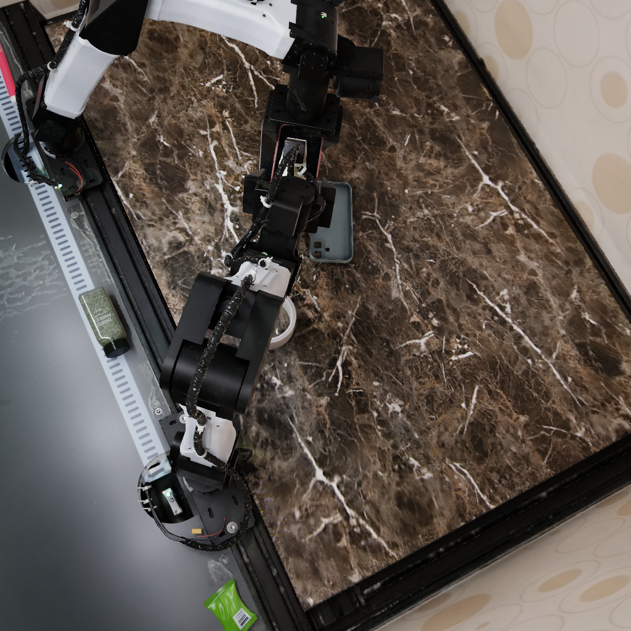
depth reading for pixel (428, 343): 1.114 m
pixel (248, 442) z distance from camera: 1.040 m
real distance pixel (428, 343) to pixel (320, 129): 0.386 m
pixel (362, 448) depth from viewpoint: 1.053 m
